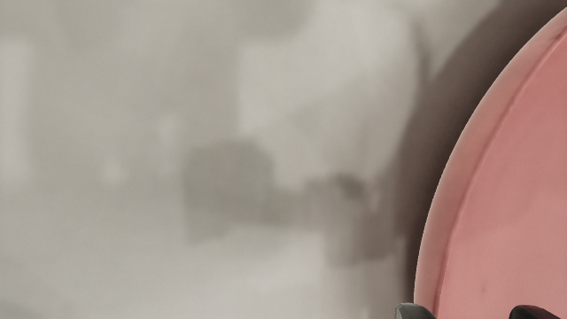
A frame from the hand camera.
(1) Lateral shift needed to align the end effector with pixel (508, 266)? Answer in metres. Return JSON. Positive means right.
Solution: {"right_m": 0.039}
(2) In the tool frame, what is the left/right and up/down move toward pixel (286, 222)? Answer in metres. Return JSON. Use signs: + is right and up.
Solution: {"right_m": -0.041, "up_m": 0.018}
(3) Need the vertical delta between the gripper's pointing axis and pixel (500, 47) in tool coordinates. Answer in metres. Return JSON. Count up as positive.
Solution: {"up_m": 0.065}
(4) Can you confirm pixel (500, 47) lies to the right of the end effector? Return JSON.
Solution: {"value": true}
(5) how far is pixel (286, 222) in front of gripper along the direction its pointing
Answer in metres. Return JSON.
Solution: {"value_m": 0.027}
